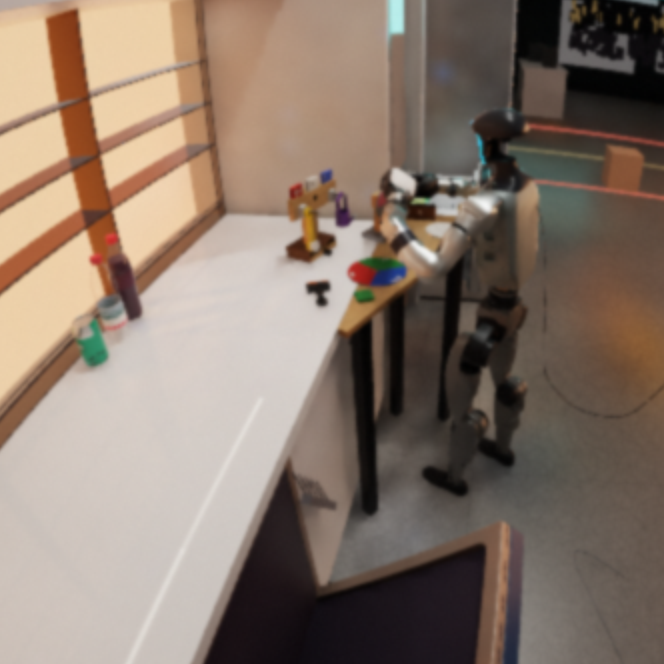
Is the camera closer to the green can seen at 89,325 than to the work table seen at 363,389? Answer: yes
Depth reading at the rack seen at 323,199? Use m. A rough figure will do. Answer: The range from the camera to the rack seen at 323,199 is 1.5 metres.
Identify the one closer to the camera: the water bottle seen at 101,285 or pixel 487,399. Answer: Of the water bottle seen at 101,285 and pixel 487,399, the one in front from the camera's view is the water bottle seen at 101,285.
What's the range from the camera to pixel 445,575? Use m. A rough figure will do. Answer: Pixel 445,575 is at a depth of 1.0 metres.
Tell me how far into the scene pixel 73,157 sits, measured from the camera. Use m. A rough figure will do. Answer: From the look of it, pixel 73,157 is 1.2 metres from the camera.
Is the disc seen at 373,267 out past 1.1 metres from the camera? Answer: yes
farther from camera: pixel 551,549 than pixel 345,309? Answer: yes
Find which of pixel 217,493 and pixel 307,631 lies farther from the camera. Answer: Comparing pixel 217,493 with pixel 307,631, the object at greater depth is pixel 307,631.
